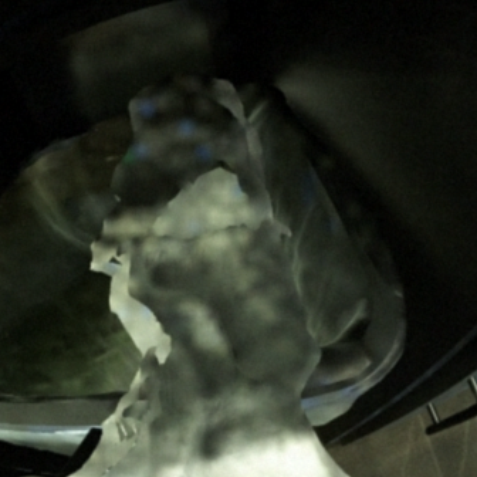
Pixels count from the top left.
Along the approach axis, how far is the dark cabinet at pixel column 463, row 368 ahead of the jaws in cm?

~8.2 cm

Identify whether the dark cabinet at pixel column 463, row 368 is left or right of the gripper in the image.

Right

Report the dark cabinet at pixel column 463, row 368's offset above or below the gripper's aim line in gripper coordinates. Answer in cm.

Down 1.8 cm

